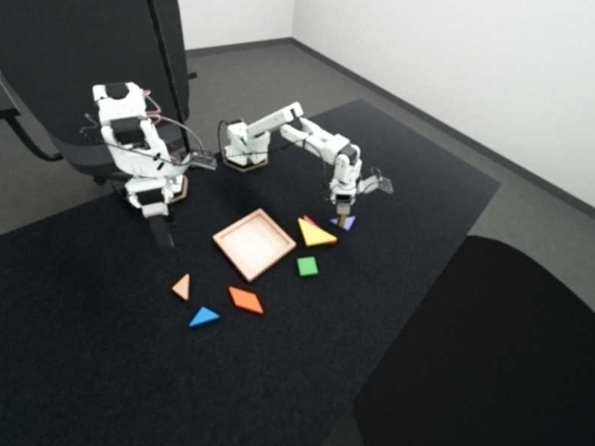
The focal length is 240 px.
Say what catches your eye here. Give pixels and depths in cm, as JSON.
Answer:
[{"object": "wooden tray", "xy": [259, 243], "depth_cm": 52.8}]

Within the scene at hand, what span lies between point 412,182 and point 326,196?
0.943 ft

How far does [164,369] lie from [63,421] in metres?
0.118

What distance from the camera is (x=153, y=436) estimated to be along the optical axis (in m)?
0.350

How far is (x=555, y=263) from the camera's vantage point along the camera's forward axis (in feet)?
5.207

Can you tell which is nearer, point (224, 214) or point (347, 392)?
point (347, 392)

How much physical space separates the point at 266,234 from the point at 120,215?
1.003 ft

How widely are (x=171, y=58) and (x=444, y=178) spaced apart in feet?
3.235

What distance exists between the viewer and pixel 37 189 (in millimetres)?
1396

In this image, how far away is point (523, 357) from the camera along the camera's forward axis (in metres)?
0.637

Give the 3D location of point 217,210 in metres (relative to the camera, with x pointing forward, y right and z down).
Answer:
(0.567, -0.181, -0.034)

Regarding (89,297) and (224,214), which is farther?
(224,214)

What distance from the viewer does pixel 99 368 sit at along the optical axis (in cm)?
38.2

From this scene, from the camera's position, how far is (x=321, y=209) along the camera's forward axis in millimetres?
610

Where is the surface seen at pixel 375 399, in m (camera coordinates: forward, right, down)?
(0.558, 0.173, 0.381)

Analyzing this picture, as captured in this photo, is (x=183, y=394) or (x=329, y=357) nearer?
(x=183, y=394)

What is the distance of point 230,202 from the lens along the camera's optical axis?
1.917 feet

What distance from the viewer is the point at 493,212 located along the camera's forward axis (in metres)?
1.796
